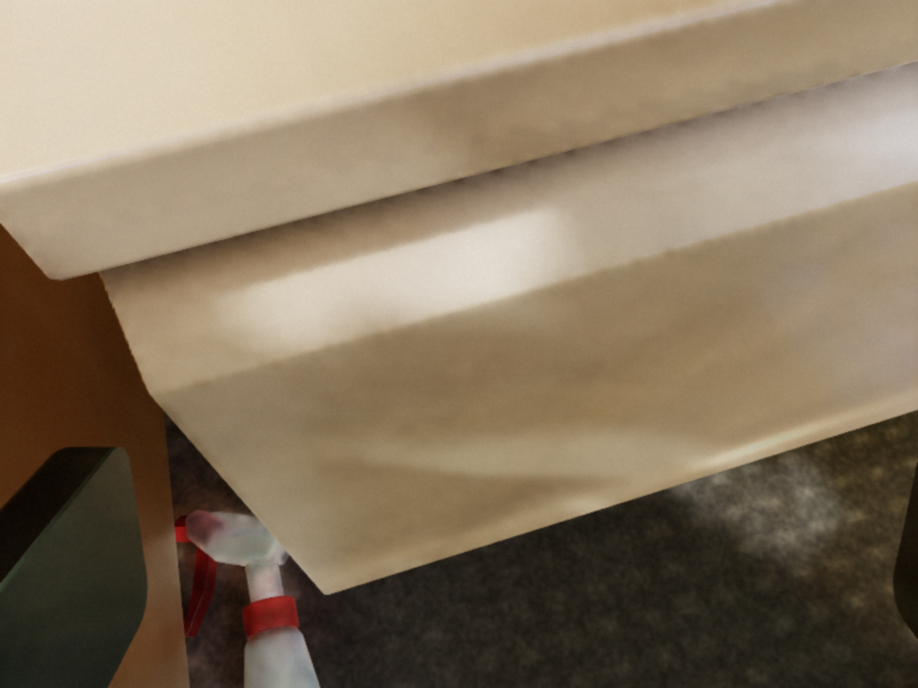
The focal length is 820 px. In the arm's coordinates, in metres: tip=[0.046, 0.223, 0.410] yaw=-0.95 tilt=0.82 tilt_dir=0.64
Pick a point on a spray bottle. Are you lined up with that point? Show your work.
Spray bottle: pixel (283, 645)
Where the gripper would land if lowered vertically: below the image
Error right in the image ≈ -0.114 m
Error up in the image ≈ 0.026 m
Image right, in the arm's axes = (cos(yaw), sin(yaw)) = (cos(-0.95), sin(-0.95)) = (0.582, -0.813)
Image up, in the arm's axes = (-sin(yaw), cos(yaw)) = (0.813, 0.582)
Move = error right · image right + error up · image up = -0.114 · (0.582, -0.813) + 0.026 · (0.813, 0.582) = (-0.045, 0.108) m
Goal = tip + move = (0.046, 0.223) + (-0.045, 0.108) = (0.001, 0.331) m
Length of the move = √((-0.045)² + 0.108²) = 0.117 m
Lined up (within 0.02 m)? 0.117 ≥ 0.02, so no
